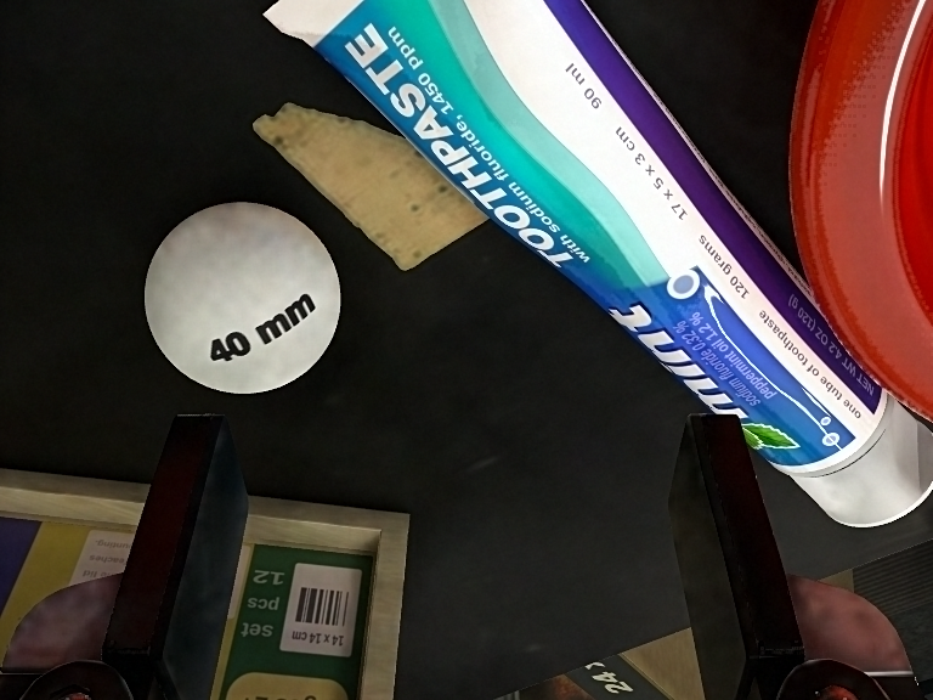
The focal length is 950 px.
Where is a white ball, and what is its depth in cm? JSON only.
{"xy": [258, 312], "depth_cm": 18.2}
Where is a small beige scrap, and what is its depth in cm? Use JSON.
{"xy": [373, 184], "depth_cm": 20.4}
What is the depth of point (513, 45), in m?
0.16
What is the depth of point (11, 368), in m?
0.24
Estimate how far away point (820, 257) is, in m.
0.15
